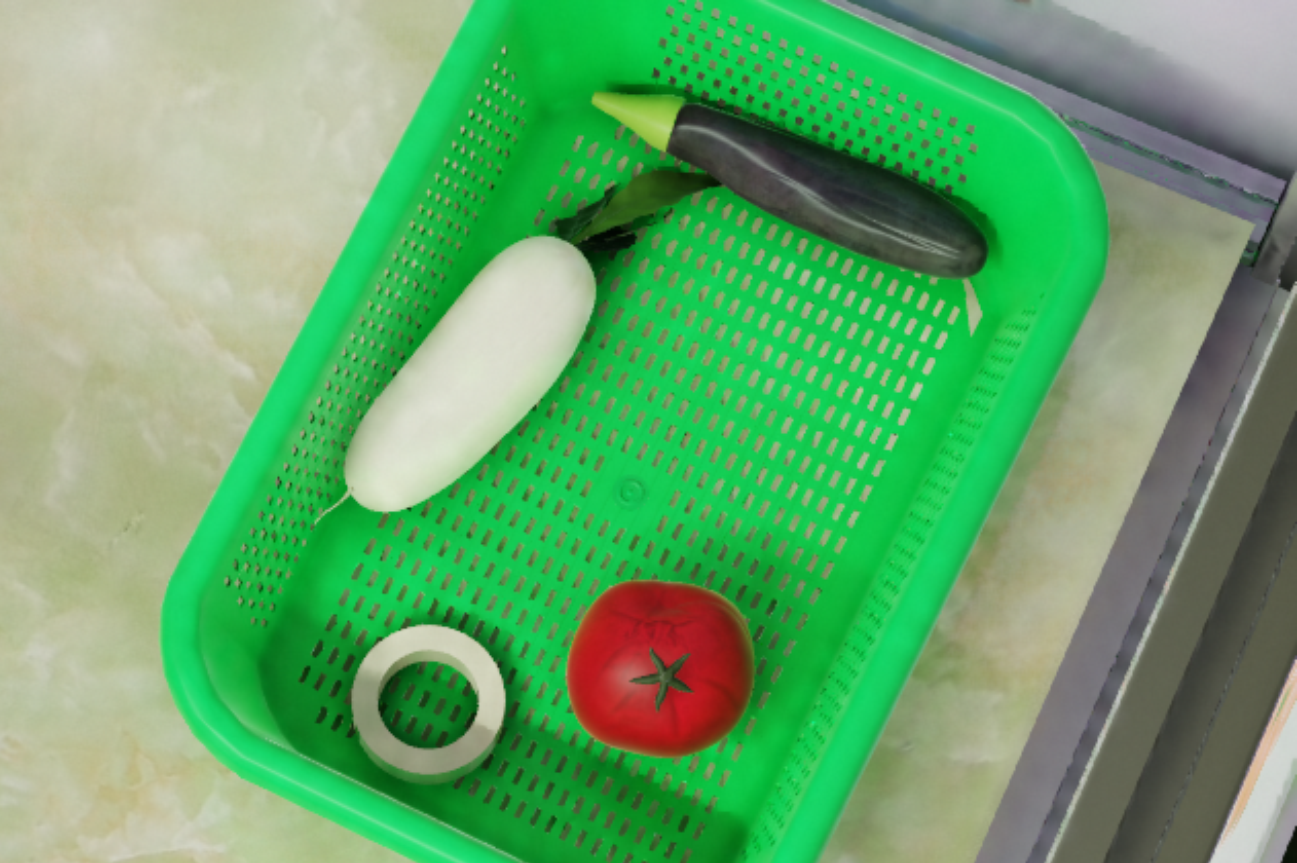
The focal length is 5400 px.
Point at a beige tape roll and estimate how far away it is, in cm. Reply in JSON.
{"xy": [471, 757], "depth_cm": 210.9}
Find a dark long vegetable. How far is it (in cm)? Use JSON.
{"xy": [808, 183], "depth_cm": 215.3}
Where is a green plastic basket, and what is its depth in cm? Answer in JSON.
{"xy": [946, 426], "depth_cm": 215.1}
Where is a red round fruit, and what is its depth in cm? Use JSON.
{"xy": [697, 652], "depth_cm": 206.3}
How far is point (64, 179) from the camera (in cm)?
220.0
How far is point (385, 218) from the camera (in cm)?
208.4
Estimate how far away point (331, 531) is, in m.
2.151
